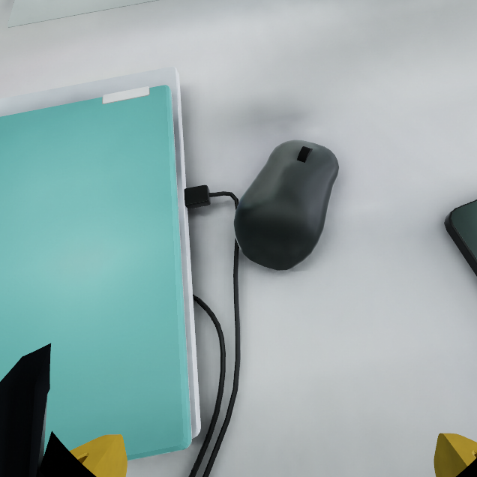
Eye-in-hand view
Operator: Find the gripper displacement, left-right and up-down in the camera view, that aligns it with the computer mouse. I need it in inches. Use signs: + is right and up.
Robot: (-0.3, +0.6)
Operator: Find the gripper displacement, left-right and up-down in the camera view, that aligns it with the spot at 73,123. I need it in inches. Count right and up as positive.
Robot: (-6.2, +2.4)
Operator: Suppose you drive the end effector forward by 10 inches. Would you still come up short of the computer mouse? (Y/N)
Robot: N.
